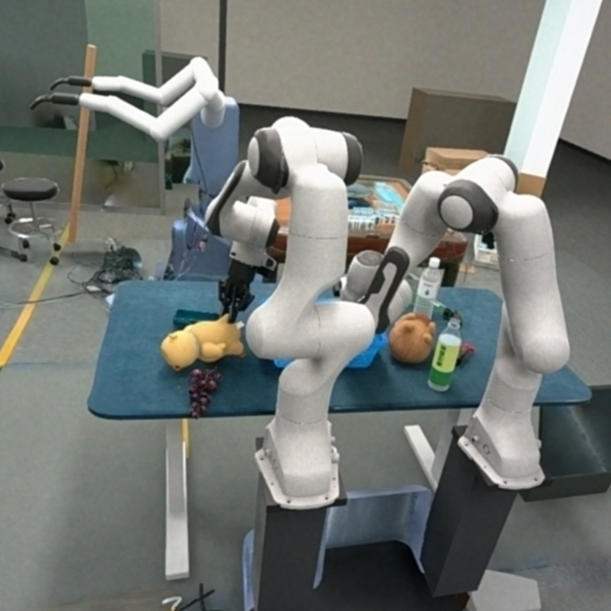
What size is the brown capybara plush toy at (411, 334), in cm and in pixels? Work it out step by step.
True size ≈ 15.6 cm
Opposite edges: (407, 363), (415, 314)
Size in pixels = √((415 - 407)² + (363 - 314)²) = 50 px
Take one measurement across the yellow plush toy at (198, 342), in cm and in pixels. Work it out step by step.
True size ≈ 21.4 cm
Opposite edges: (161, 350), (240, 334)
Size in pixels = √((240 - 161)² + (350 - 334)²) = 81 px
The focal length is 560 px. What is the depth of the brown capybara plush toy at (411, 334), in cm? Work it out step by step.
Depth = focal length · true size / size in pixels = 560 · 15.6 / 50 = 174.7 cm
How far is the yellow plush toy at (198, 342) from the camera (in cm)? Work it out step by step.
Depth = focal length · true size / size in pixels = 560 · 21.4 / 81 = 148.0 cm
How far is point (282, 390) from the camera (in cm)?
113.7
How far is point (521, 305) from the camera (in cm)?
114.1
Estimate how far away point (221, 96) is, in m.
2.34
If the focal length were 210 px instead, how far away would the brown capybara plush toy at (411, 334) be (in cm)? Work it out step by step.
Depth = focal length · true size / size in pixels = 210 · 15.6 / 50 = 65.5 cm
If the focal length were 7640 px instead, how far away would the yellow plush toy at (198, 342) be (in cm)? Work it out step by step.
Depth = focal length · true size / size in pixels = 7640 · 21.4 / 81 = 2018.5 cm
